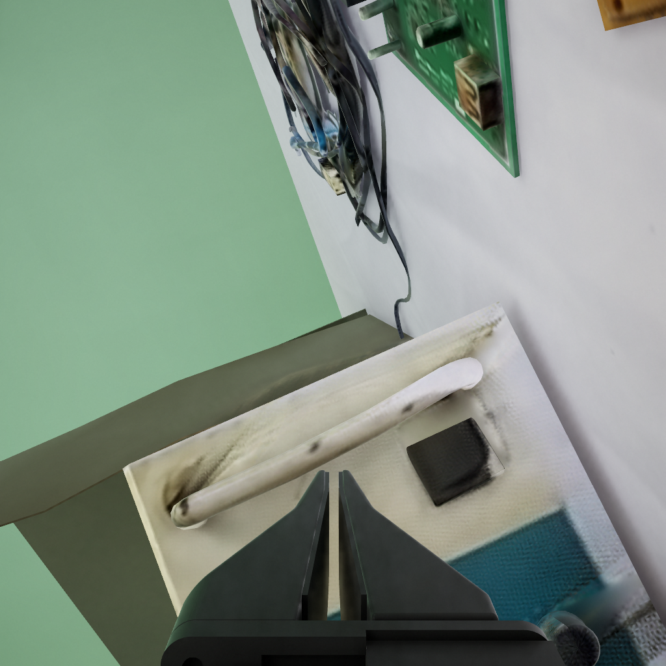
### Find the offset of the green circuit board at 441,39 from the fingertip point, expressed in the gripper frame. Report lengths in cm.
right by 3.0; up by 11.9; forward by 2.8

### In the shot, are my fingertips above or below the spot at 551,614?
above

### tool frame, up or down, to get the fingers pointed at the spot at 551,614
down

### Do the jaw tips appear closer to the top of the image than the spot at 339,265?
no

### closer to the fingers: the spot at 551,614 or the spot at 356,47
spot at 551,614

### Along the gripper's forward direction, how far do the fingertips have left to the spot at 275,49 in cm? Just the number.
24.3

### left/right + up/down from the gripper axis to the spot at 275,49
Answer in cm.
left by 3.1; up by 16.1

